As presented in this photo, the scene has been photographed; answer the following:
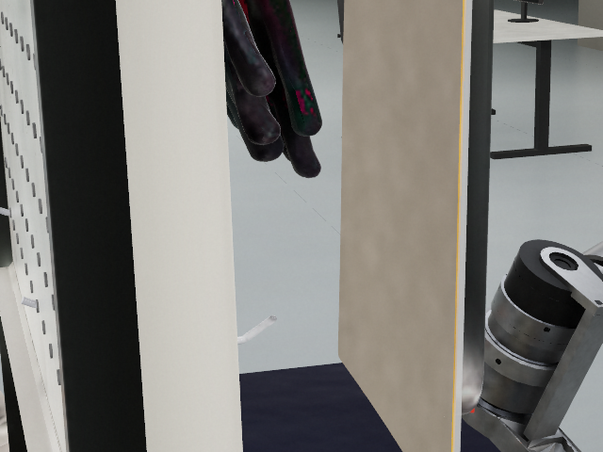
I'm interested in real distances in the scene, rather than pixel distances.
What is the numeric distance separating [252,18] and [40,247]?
0.402ft

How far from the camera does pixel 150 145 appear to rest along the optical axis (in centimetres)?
13.7

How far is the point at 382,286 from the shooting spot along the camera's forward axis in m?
0.37

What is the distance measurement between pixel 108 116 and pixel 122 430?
0.128ft

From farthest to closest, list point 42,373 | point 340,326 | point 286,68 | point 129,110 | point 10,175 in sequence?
1. point 10,175
2. point 42,373
3. point 286,68
4. point 340,326
5. point 129,110

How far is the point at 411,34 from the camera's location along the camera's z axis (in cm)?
34.0

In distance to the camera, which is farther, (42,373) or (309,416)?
(309,416)

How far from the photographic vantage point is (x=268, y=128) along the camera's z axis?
19.26 inches

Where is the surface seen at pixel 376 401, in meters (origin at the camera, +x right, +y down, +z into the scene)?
(0.023, 0.054, 0.384)

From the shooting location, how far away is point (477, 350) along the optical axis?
33.0 cm

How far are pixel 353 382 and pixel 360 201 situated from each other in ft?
6.22

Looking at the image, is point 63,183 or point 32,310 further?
point 32,310

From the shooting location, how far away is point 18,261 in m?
0.67

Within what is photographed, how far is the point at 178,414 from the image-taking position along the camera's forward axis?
145 millimetres

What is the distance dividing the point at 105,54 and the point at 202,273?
2.7 centimetres

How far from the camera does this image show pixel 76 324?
0.15 metres

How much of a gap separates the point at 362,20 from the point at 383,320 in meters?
0.09

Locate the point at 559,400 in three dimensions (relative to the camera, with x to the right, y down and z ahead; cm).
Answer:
(17.0, 11.5, 82.0)

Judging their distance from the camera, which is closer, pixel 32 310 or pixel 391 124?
pixel 391 124

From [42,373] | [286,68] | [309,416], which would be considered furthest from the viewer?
[309,416]

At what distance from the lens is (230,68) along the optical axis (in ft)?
1.62

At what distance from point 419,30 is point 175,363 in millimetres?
207

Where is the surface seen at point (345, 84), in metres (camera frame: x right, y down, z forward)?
(0.014, -0.047, 0.408)
